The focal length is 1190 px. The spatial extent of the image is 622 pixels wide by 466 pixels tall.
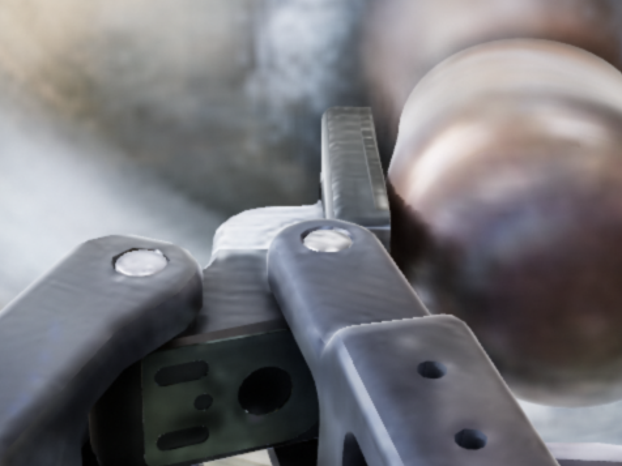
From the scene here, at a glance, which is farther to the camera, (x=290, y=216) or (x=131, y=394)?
(x=290, y=216)

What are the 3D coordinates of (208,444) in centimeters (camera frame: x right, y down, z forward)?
(-1.0, 2.1, 12.0)

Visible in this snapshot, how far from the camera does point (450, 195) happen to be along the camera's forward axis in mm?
130

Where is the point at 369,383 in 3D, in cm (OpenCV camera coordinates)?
(0.5, 1.2, 9.2)

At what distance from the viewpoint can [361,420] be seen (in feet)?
0.301

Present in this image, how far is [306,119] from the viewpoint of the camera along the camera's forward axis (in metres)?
0.160

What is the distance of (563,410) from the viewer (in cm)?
20.2

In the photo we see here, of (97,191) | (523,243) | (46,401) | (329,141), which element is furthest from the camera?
(97,191)

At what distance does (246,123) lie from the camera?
0.161 m

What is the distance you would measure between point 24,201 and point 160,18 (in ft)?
0.144

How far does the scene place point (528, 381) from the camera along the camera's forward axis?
0.458ft

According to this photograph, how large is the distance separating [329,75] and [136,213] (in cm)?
3.9

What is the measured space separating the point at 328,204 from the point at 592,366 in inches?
1.39

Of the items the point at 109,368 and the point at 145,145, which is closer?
the point at 109,368

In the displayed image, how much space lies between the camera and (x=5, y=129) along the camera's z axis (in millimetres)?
174

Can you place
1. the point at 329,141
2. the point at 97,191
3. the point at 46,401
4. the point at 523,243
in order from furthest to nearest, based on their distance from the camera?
1. the point at 97,191
2. the point at 329,141
3. the point at 523,243
4. the point at 46,401

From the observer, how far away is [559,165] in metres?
0.124

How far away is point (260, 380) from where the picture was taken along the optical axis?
119mm

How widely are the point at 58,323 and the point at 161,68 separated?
0.061 metres

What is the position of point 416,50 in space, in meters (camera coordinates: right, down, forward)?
(0.014, -0.024, 0.153)

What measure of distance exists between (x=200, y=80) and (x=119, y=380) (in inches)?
2.18

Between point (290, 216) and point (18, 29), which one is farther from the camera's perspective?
point (18, 29)
